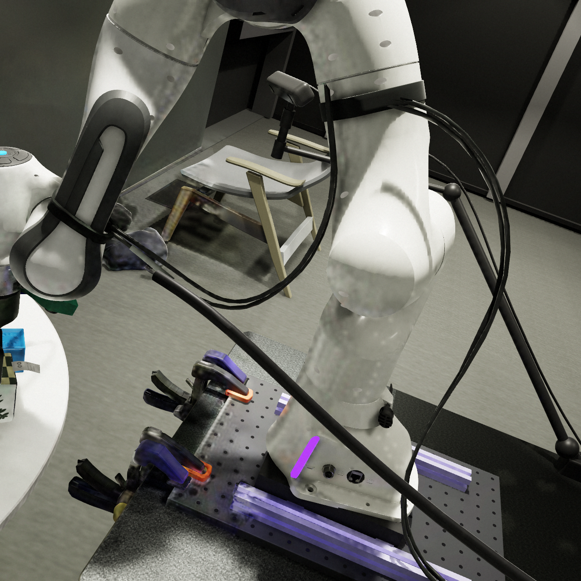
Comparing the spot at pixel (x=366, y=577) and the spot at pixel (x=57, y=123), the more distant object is the spot at pixel (x=57, y=123).
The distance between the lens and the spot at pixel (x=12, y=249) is 0.701m.
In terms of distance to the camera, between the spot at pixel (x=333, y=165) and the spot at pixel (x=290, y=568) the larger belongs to the spot at pixel (x=290, y=568).
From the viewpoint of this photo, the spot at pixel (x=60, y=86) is 2.530m away.
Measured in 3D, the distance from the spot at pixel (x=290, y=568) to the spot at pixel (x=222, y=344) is 1.834m.
